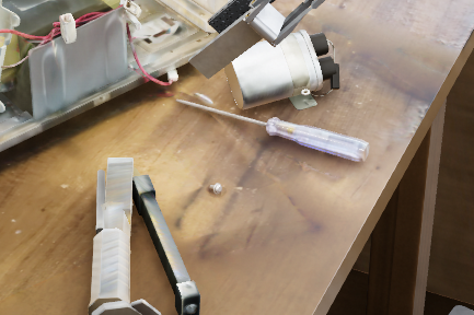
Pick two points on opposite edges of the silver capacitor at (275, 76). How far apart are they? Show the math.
True size ~ 9.4 cm
Edge pixels: (230, 90), (334, 60)
Size in the image = sqrt((334 - 230)**2 + (90 - 60)**2) = 108 px
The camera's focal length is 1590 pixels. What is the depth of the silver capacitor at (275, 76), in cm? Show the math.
Distance = focal length * true size / size in the image = 1590 * 9.4 / 108 = 138.4 cm
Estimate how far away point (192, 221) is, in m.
1.25
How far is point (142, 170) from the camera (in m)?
1.30
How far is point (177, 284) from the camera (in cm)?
115.1
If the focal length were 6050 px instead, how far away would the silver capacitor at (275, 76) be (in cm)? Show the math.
Distance = focal length * true size / size in the image = 6050 * 9.4 / 108 = 526.6 cm
